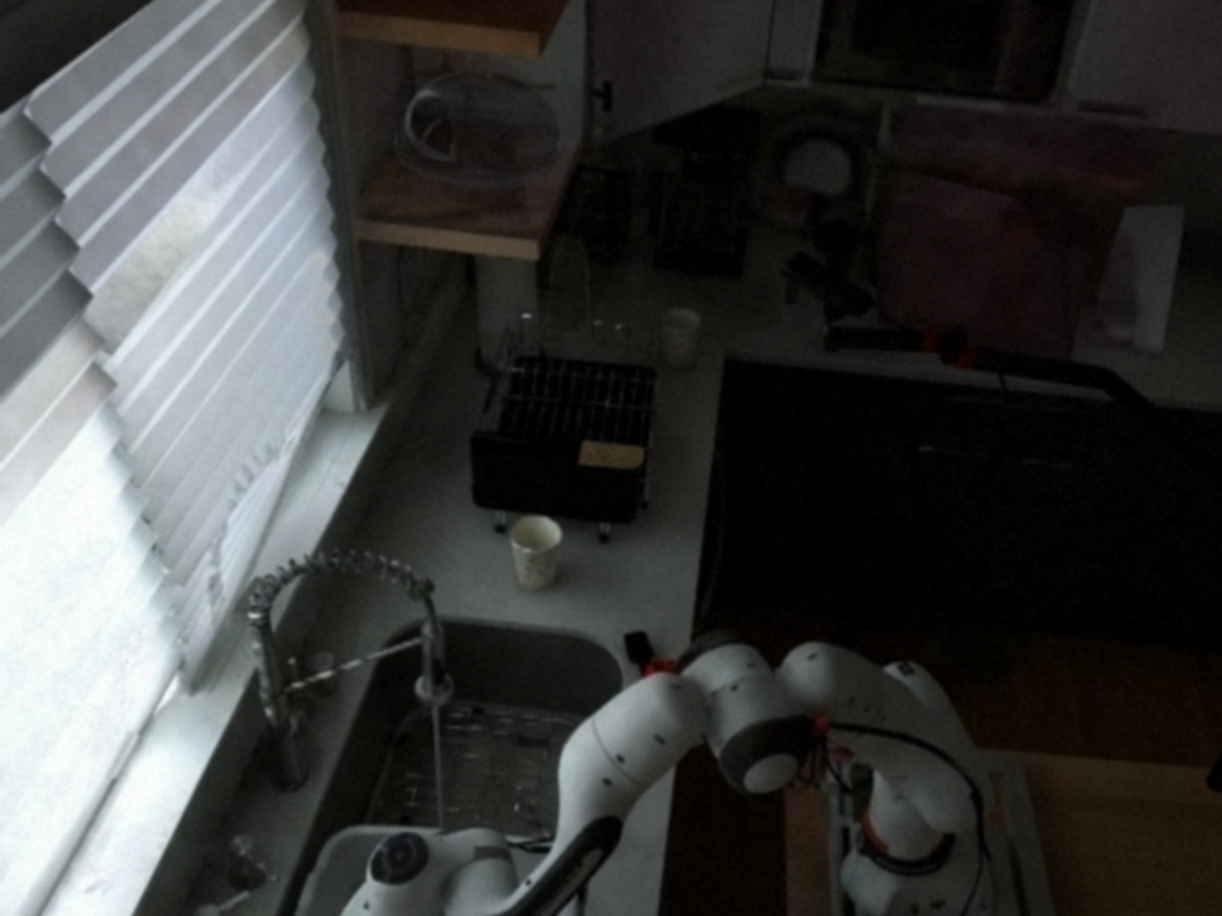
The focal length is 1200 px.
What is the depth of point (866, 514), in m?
3.055
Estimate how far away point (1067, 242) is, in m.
2.594
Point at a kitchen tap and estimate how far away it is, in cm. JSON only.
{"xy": [432, 686], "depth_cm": 165.6}
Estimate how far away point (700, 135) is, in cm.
279.2
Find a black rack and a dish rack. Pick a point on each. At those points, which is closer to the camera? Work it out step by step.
Black rack: at (528, 457), depth ~ 214.2 cm
Dish rack: at (568, 385), depth ~ 247.3 cm
Depths: 214.2 < 247.3
Answer: black rack
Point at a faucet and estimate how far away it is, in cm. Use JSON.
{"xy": [288, 752], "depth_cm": 168.6}
